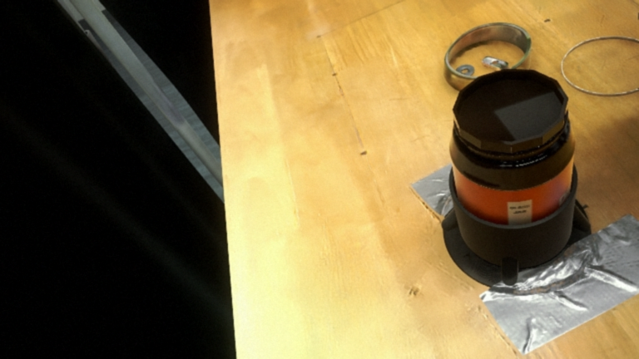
Point (532, 98) sits 27.5 cm from the camera.
The dark jar at (499, 112) sits 27.6 cm from the camera.
The black jar holder at (524, 244) sits 31.0 cm from the camera.
Point (17, 22) sits 67.0 cm from the camera.
